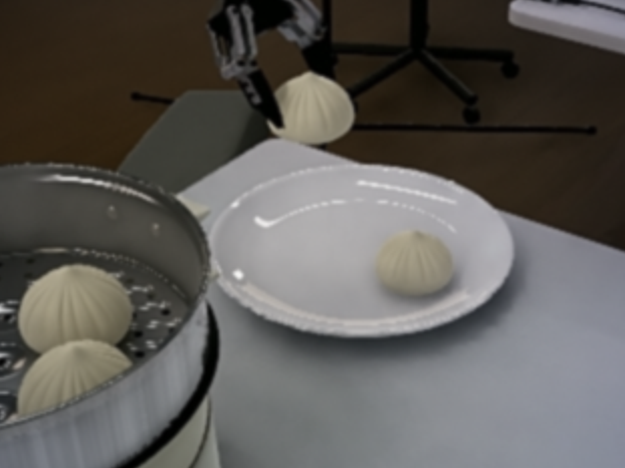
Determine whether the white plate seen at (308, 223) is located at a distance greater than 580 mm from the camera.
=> yep
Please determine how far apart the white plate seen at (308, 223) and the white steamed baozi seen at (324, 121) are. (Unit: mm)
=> The distance is about 237 mm.
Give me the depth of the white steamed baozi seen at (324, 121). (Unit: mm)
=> Around 860 mm.
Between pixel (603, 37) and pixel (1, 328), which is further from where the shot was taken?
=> pixel (603, 37)
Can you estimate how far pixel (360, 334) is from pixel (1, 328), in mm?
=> Looks like 318 mm.
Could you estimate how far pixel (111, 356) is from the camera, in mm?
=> Its depth is about 627 mm.
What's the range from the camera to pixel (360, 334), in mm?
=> 889 mm.
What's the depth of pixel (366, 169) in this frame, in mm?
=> That's 1142 mm.
